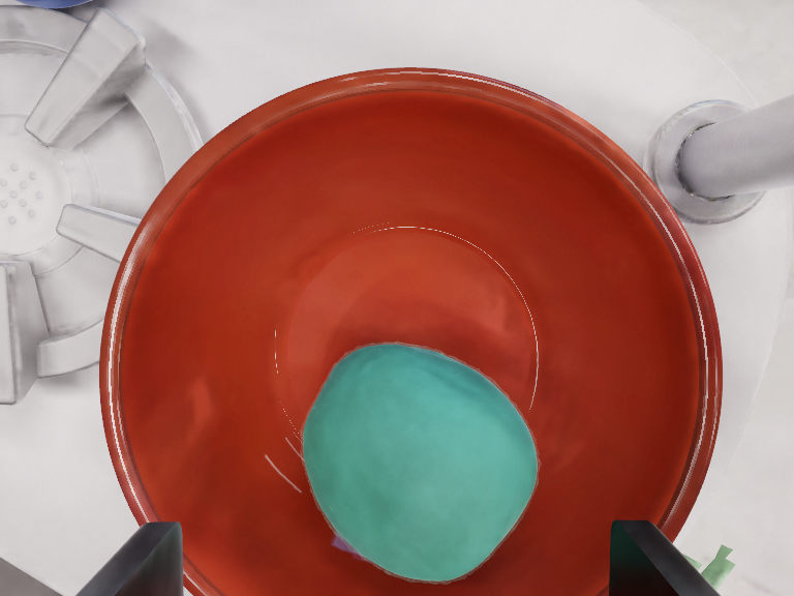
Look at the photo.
the green ball width across = 6 centimeters
